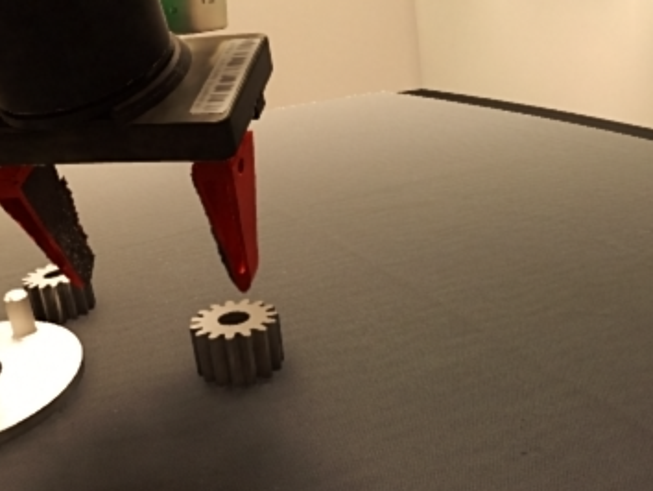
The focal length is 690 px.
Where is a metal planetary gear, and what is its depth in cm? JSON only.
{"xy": [229, 357], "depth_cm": 30.7}
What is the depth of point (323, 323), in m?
0.363
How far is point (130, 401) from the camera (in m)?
0.315
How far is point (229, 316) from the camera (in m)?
0.330
